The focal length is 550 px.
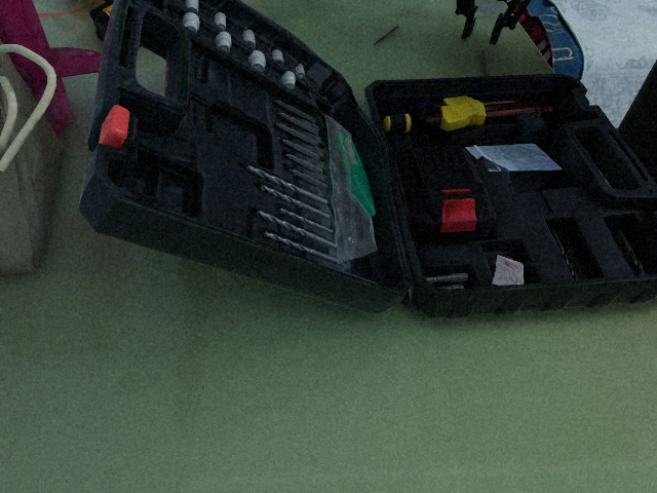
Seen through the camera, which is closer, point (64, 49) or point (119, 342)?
point (119, 342)

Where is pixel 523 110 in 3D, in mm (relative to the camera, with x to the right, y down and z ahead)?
(215, -151, 604)

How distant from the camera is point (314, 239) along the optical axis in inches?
16.67

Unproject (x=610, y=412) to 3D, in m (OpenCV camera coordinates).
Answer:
(0.214, 0.126, 0.414)

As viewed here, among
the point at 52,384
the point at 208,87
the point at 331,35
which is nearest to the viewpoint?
the point at 52,384

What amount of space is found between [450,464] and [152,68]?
56.3 cm

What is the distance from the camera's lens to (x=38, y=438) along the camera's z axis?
1.260 ft

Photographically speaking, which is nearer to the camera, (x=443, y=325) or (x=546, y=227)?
(x=443, y=325)

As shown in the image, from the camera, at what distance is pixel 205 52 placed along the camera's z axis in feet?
1.526

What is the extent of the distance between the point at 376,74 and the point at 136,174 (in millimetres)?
416

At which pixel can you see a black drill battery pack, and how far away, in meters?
(427, 178), 0.488 meters

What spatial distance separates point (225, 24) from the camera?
19.66 inches

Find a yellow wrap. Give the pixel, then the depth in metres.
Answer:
[463, 109], 0.575 metres

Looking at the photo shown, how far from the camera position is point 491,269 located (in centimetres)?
48.0

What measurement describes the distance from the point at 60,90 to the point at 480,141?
0.452 meters

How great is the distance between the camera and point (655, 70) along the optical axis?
2.178 ft

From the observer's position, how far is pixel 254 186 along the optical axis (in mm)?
417

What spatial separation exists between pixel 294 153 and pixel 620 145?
13.00 inches

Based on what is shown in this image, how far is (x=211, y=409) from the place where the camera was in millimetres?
403
